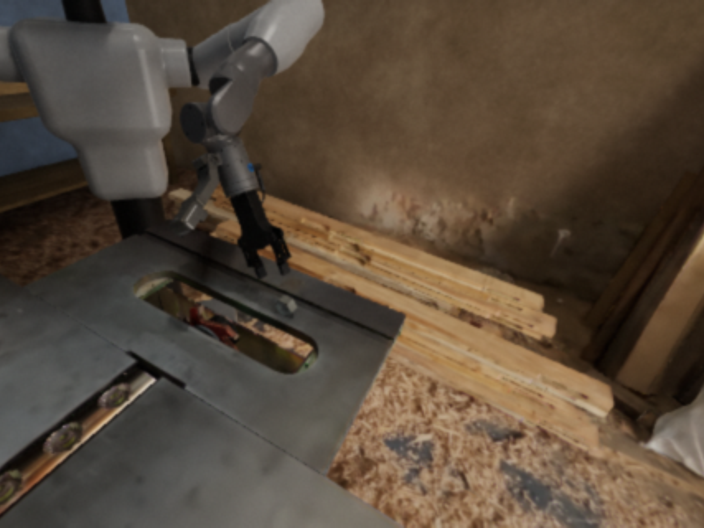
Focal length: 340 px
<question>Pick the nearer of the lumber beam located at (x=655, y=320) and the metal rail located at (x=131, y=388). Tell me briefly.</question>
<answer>Should be the metal rail.</answer>
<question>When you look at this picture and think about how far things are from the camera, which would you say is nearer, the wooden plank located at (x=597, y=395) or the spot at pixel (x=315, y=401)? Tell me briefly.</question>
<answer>That's the spot at pixel (x=315, y=401).</answer>
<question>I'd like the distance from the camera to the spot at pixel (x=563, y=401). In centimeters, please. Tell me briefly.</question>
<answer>It's roughly 144.6 cm from the lens.</answer>
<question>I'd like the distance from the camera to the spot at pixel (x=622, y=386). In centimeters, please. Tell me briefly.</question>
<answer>About 174.1 cm.</answer>
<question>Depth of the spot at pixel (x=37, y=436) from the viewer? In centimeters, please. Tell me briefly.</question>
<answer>40.2 cm or so.</answer>
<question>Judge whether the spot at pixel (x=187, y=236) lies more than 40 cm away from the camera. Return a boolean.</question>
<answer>true</answer>
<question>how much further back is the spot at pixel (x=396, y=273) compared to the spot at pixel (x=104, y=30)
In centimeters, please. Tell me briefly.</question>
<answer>by 121.1 cm</answer>
